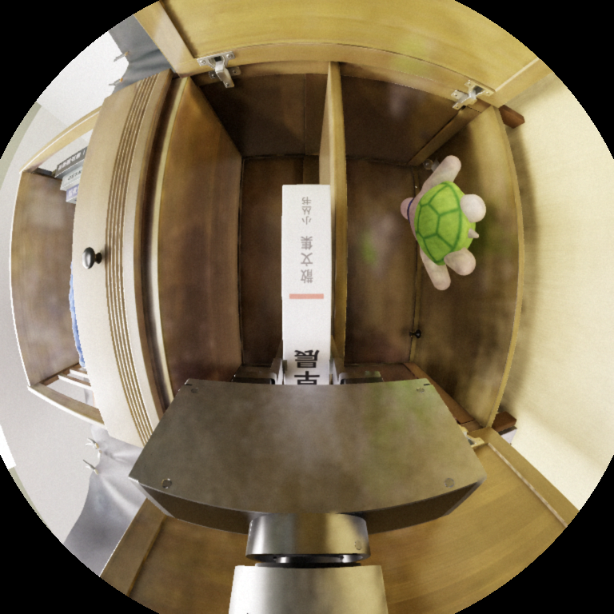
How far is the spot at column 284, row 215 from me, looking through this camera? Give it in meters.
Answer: approximately 0.161 meters
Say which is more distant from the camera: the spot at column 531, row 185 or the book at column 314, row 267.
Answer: the spot at column 531, row 185
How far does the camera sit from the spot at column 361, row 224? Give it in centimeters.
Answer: approximately 54.7 centimeters
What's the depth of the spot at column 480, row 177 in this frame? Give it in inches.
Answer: approximately 11.2 inches
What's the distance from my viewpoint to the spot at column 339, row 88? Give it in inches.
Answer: approximately 7.8 inches
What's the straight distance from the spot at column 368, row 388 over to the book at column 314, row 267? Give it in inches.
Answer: approximately 3.6 inches
